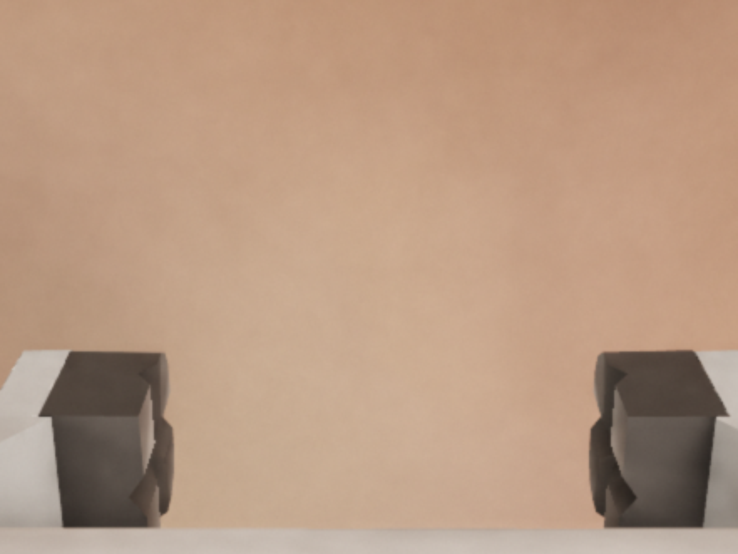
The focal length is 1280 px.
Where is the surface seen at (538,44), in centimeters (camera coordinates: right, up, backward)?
(4.7, 6.4, -35.5)

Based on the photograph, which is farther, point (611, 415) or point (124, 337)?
point (124, 337)

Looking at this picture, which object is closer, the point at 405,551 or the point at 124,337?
the point at 405,551

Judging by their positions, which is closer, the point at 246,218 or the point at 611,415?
the point at 611,415

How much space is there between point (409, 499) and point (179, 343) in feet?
0.29

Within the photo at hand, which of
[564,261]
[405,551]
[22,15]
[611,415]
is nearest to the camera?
[405,551]

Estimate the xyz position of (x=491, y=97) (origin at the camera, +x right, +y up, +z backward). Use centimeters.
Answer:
(3.4, 5.0, -36.0)

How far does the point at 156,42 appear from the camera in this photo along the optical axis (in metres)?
0.35

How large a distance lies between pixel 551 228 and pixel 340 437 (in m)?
0.09

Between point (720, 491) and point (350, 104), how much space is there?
0.830 ft

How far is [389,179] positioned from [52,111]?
9.7 cm

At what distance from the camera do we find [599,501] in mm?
136

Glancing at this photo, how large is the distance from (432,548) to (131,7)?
292 mm

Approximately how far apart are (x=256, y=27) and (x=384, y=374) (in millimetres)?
110

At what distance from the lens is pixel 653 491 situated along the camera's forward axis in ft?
0.40

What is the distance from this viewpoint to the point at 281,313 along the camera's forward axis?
1.256 ft

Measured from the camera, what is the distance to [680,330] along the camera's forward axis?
0.38 m

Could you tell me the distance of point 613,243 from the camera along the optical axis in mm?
375

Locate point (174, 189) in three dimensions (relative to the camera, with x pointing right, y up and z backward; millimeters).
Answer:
(-56, 25, -370)

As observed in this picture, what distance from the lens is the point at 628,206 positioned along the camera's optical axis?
1.217 ft

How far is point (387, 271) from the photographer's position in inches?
14.89

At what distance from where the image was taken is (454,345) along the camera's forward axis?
38.6cm

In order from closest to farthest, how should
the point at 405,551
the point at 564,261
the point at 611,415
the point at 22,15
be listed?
the point at 405,551, the point at 611,415, the point at 22,15, the point at 564,261
